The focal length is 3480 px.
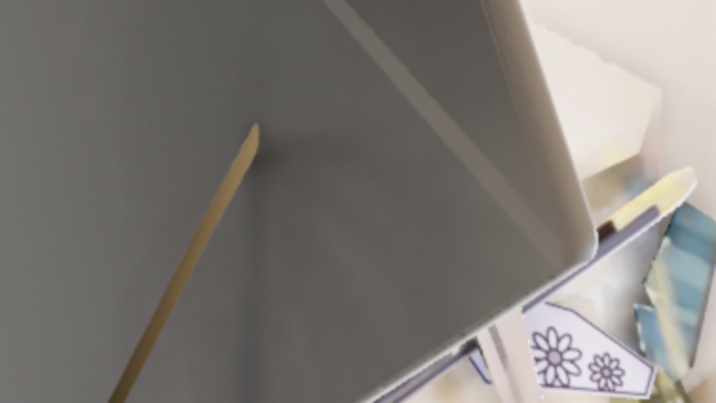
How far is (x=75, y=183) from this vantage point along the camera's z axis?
654mm

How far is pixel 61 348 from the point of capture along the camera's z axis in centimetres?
67.3

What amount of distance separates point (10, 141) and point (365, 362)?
13.6 cm

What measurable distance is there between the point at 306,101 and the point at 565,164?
0.069 m

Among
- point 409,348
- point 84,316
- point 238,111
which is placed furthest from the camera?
point 84,316

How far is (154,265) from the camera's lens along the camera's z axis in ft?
2.065

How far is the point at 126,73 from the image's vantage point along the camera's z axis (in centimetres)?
62.6

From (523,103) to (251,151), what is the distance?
8.5cm

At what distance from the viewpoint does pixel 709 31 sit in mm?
1075

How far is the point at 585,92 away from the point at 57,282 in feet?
1.292

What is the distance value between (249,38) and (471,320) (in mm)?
75

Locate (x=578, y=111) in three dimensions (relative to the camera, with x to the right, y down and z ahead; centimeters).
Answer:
(6.5, -2.7, 103.6)

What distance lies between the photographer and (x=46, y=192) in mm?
666

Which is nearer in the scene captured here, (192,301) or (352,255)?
(352,255)

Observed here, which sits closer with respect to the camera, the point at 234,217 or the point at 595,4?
the point at 234,217

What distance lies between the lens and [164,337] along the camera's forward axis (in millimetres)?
631

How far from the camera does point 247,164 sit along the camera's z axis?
0.587 m

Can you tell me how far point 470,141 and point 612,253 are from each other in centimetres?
51.0

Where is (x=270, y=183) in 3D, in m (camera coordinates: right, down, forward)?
(-0.015, -0.003, 0.584)

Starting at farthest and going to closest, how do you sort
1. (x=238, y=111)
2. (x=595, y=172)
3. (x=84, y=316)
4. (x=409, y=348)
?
1. (x=595, y=172)
2. (x=84, y=316)
3. (x=238, y=111)
4. (x=409, y=348)

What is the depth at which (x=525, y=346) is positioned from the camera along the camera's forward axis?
0.985 meters

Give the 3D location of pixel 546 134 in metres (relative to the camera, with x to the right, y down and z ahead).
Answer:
(0.028, -0.010, 0.512)

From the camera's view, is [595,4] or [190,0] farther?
[595,4]
